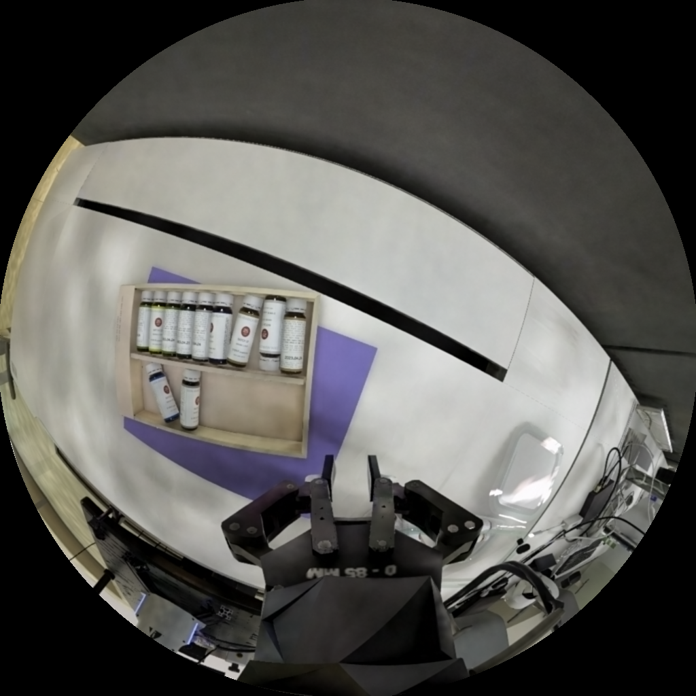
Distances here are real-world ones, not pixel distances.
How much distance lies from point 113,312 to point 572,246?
66.5 cm

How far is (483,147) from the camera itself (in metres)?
0.158

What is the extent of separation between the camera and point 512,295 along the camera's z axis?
282 millimetres

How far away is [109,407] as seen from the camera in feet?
0.829

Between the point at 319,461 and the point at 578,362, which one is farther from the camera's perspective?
the point at 578,362

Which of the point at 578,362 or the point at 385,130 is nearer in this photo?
the point at 385,130

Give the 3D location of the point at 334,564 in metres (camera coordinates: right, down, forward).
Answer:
(-0.006, 0.092, 0.074)

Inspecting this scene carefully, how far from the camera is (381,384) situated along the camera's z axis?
0.909 feet

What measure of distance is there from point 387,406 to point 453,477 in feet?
0.526

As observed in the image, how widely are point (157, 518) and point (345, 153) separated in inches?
27.18

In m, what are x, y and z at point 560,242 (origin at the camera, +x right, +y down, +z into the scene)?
(0.284, -0.142, 0.212)

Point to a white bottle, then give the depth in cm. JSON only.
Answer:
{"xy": [216, 335], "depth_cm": 23.4}

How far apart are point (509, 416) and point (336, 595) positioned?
13.75 inches

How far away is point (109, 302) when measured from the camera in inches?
9.56

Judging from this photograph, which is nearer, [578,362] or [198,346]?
[198,346]

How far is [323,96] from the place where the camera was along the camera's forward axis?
16.2cm

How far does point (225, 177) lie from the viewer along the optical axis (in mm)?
245

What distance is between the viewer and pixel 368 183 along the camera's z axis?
0.851 feet
